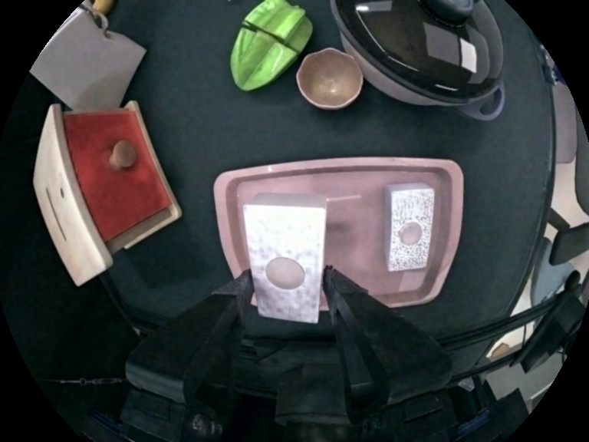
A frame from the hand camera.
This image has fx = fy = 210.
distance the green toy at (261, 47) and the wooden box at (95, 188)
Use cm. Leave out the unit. 16.0
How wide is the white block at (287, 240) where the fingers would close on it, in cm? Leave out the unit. 3.6
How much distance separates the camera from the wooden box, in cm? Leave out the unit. 10.9
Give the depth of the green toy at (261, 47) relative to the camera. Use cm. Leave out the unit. 10.3
